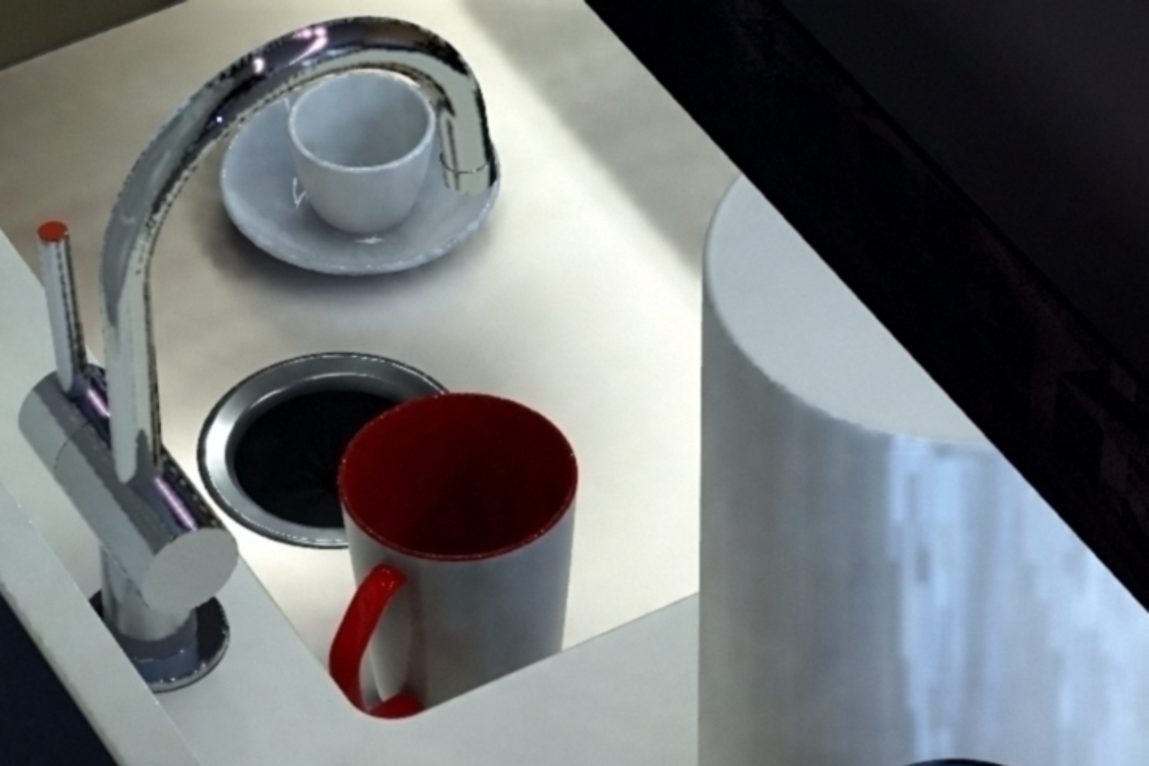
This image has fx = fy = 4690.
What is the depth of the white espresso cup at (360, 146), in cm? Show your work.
Real size ≈ 7.0 cm
Edges: (360, 71), (360, 232)
Size in pixels = 232 - 71 = 161 px
Distance from the camera = focal length * real size / size in pixels = 4690 * 7.0 / 161 = 203.9 cm
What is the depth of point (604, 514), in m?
1.908
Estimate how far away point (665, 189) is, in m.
2.042
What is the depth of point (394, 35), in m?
1.516
